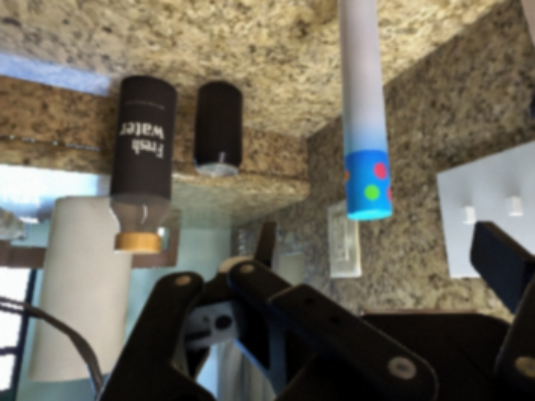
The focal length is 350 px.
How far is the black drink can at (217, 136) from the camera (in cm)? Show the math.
True span ≈ 13.0 cm
Edges: (216, 177), (220, 81)
Span in pixels = √((220 - 216)² + (177 - 81)²) = 96 px
Distance from the camera = focal length × true span / span in pixels = 350 × 13.0 / 96 = 47.4 cm
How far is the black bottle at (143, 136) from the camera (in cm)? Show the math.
True span ≈ 20.0 cm
Edges: (137, 231), (147, 75)
Span in pixels = √((147 - 137)² + (231 - 75)²) = 156 px
Distance from the camera = focal length × true span / span in pixels = 350 × 20.0 / 156 = 44.9 cm
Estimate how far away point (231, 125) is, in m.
0.46
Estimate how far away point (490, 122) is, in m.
0.35
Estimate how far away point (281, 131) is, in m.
0.65
